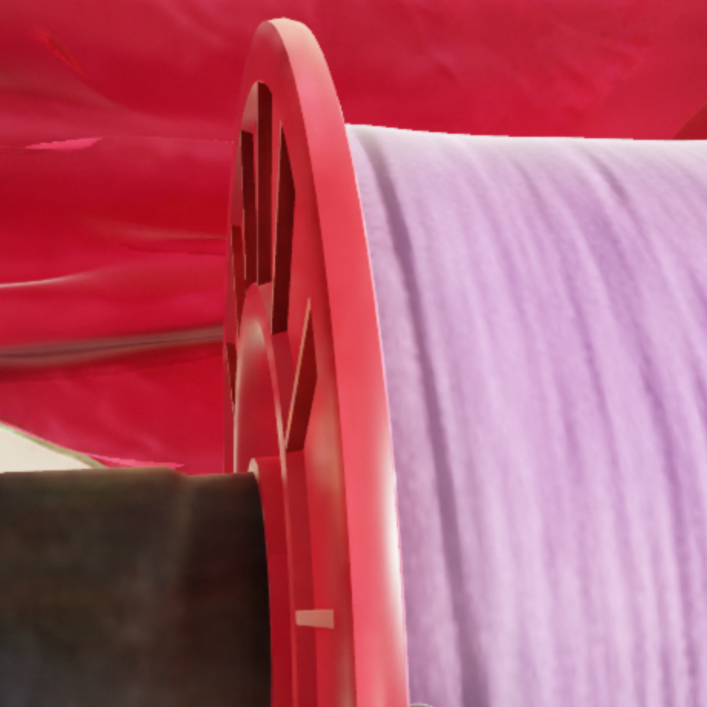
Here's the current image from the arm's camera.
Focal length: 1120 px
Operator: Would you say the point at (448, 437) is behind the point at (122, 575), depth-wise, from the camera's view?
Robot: no
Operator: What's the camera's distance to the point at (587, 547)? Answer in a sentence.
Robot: The z-distance from the camera to the point at (587, 547) is 12.1 cm.
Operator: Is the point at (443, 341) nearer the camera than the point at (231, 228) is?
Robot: yes
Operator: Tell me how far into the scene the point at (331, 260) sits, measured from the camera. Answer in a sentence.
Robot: The point at (331, 260) appears at a camera distance of 11.4 cm.
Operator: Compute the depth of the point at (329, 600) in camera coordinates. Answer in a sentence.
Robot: The z-distance from the camera to the point at (329, 600) is 12.6 cm.
